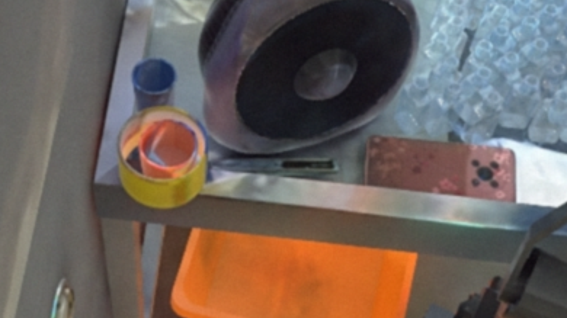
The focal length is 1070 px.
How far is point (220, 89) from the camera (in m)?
1.098
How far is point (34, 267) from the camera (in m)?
0.869
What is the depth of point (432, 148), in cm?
122.7
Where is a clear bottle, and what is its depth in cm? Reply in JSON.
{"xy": [521, 100], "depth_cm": 122.0}
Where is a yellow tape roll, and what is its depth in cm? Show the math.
Location: (163, 180)
Edge pixels: (162, 106), (162, 208)
Size in the image = 208 - 106 = 102 px
Physical size ≈ 10.7 cm
Distance = focal length · physical size / size in the image = 1070 · 10.7 / 102 = 112.2 cm
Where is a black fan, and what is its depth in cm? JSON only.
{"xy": [349, 15], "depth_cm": 106.8}
